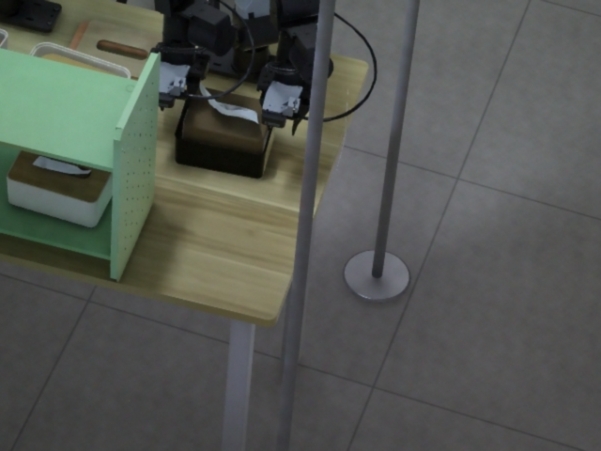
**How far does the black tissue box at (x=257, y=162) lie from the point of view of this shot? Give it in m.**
Somewhere near 4.49 m.

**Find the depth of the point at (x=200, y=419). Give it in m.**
5.10 m, roughly.

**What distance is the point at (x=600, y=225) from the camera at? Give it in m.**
The depth is 5.51 m.

